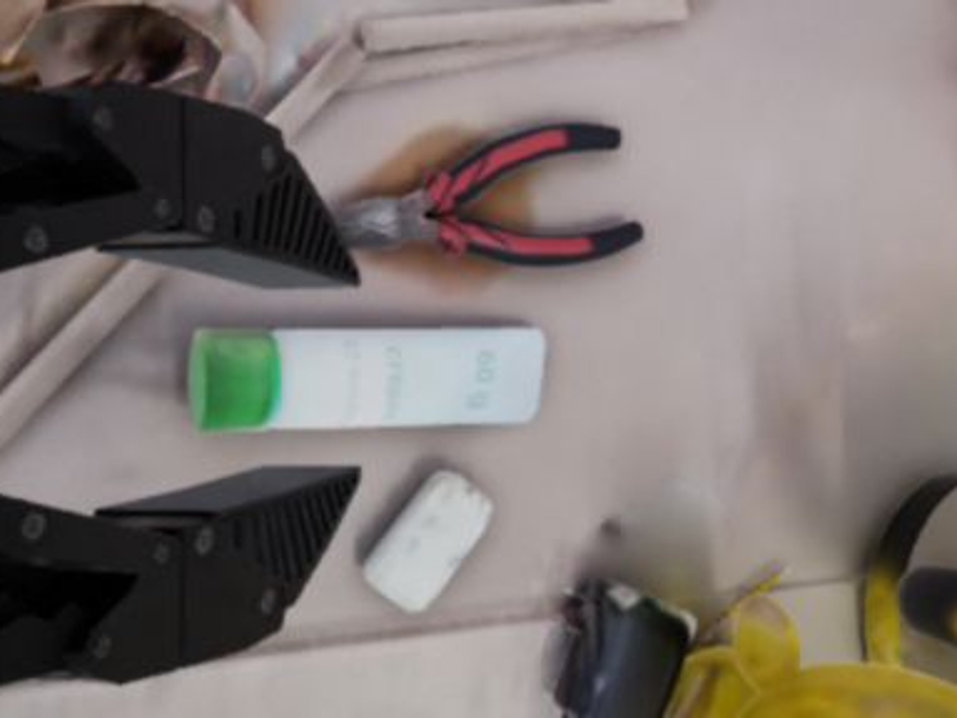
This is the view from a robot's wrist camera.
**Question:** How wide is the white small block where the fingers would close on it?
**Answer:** About 28 millimetres.

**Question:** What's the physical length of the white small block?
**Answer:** About 49 millimetres.

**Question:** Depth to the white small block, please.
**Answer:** About 271 millimetres.

